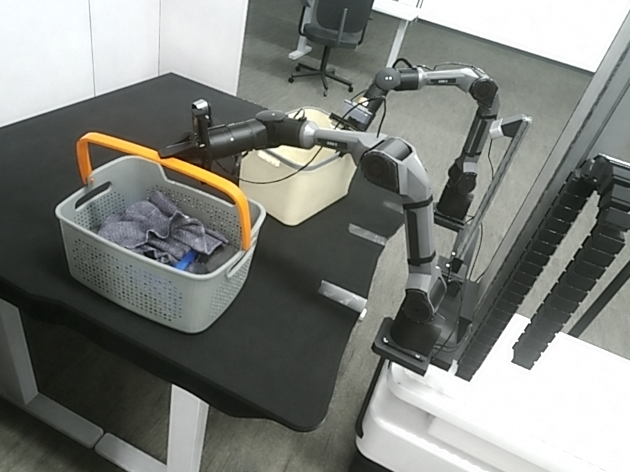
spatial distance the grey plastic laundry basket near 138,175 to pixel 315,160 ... 63.8 cm
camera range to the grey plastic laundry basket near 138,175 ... 106.0 cm
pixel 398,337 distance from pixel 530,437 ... 46.2 cm
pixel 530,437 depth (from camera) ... 111.2 cm
